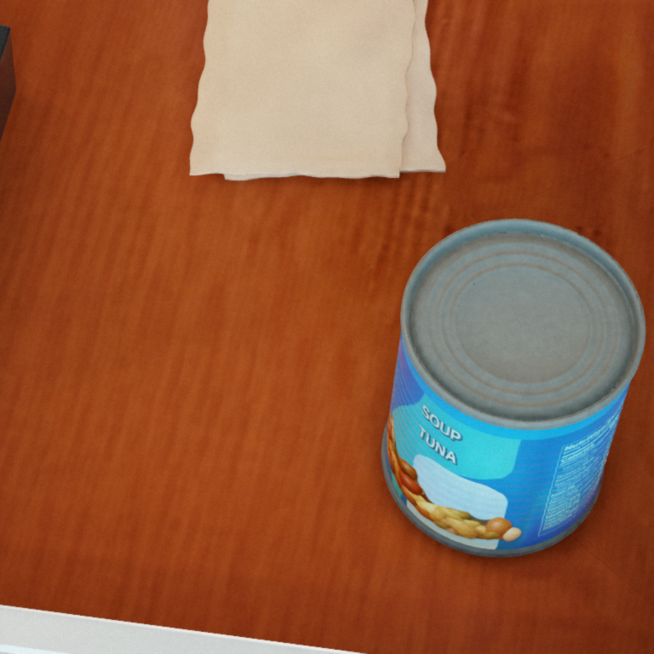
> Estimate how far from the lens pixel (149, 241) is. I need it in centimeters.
74.8 centimeters.
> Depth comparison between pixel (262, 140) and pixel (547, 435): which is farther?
Pixel (262, 140).
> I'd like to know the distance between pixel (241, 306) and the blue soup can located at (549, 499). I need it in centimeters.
12.5 centimeters.
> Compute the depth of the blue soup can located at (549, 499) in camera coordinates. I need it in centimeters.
67.0 centimeters.
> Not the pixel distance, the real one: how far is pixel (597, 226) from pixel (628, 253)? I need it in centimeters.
1.3 centimeters.
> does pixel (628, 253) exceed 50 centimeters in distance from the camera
Yep.
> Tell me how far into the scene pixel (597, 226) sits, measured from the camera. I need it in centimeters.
76.0 centimeters.
